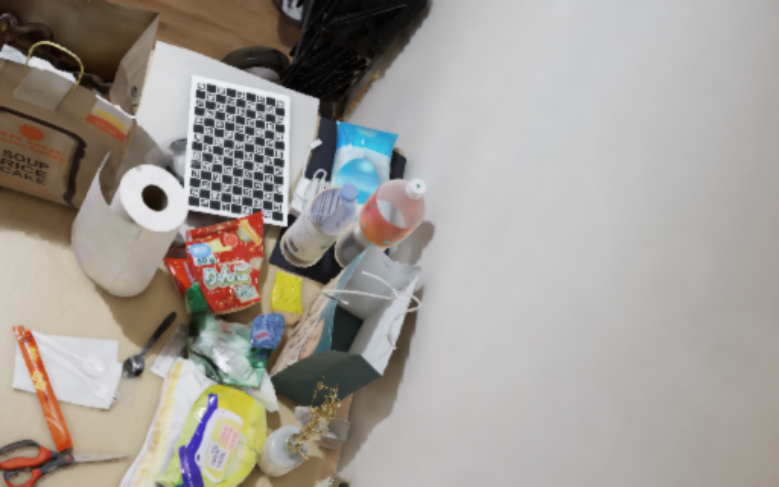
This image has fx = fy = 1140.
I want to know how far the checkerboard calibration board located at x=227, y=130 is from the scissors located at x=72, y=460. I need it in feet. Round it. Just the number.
2

